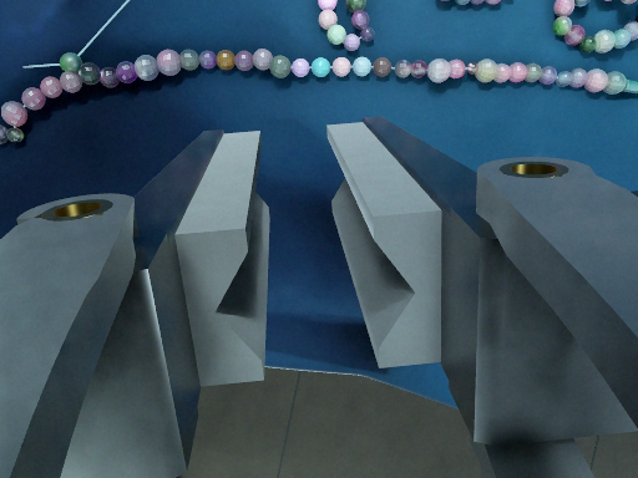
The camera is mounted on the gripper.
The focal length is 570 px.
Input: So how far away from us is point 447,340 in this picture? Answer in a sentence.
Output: The camera is 6.4 centimetres from point 447,340.
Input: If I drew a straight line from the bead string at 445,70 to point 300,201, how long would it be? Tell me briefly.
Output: About 8.4 centimetres apart.
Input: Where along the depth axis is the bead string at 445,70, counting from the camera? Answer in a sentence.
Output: It's about 24.6 centimetres away.
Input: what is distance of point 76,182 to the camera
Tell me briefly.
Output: Around 23.4 centimetres.
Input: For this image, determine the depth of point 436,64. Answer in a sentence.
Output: The depth is 24.6 centimetres.
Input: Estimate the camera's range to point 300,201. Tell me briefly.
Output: Roughly 25.0 centimetres from the viewpoint.
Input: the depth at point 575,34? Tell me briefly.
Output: 26.0 centimetres, roughly.
